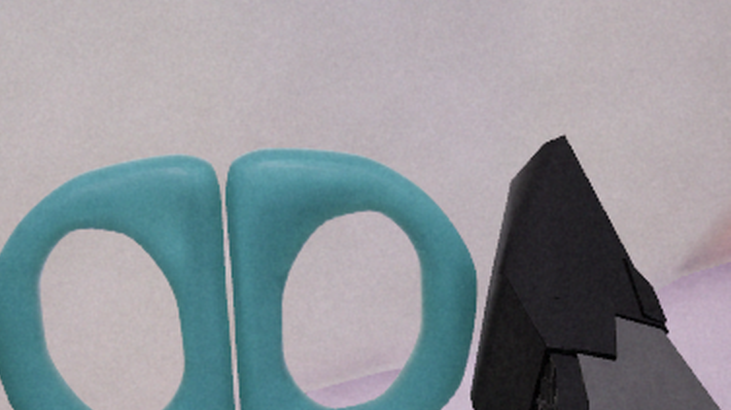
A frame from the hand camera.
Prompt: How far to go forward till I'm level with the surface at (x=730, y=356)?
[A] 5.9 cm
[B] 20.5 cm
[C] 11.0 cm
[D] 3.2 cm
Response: A

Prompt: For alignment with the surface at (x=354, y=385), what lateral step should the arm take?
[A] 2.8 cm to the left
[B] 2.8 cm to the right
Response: B

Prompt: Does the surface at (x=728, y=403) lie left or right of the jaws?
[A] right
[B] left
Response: A

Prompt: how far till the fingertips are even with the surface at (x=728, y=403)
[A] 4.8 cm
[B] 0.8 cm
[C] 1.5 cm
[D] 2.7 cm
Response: A

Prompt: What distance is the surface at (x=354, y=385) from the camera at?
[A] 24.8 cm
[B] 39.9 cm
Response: A

